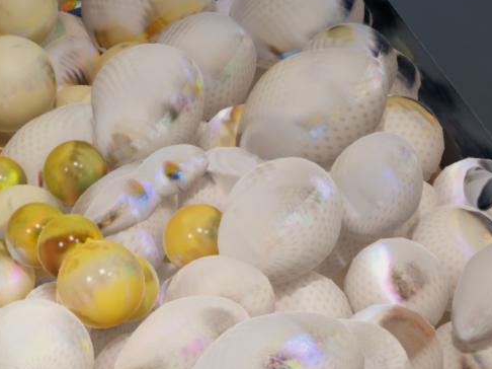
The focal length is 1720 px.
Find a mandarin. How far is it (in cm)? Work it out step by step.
Position in the image: (94, 274)
Edge pixels: (69, 253), (134, 312)
Span in pixels = √((134 − 69)² + (312 − 253)²) = 88 px
Actual span ≈ 6.2 cm
Depth = focal length × actual span / span in pixels = 1720 × 6.2 / 88 = 121.2 cm
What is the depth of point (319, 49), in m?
1.438
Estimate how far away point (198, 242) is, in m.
1.292
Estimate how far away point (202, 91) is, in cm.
144.6
